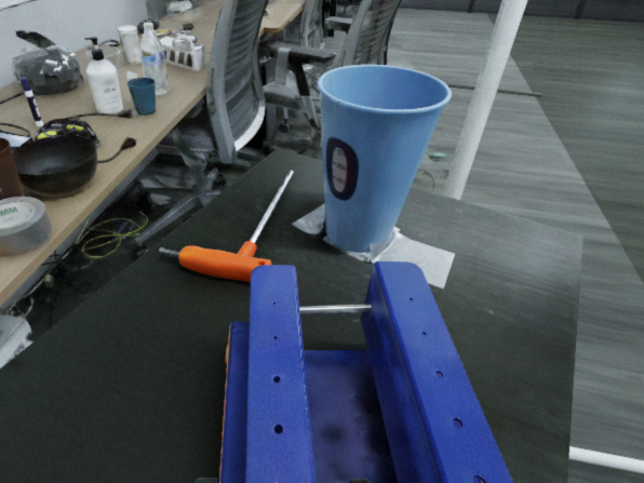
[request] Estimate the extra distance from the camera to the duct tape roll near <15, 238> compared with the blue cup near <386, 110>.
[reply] About 374 mm.
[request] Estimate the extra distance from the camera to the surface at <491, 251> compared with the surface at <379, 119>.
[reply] About 114 mm.
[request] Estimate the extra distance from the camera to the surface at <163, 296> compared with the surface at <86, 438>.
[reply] About 85 mm.
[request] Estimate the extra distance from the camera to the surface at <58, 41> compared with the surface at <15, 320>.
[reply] About 406 mm.
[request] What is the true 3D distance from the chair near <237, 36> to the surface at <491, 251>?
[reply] About 1160 mm.
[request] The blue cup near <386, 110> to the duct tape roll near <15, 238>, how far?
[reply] About 668 mm.
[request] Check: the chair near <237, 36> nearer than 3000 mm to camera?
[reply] Yes.
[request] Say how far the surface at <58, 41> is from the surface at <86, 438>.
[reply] About 1711 mm.
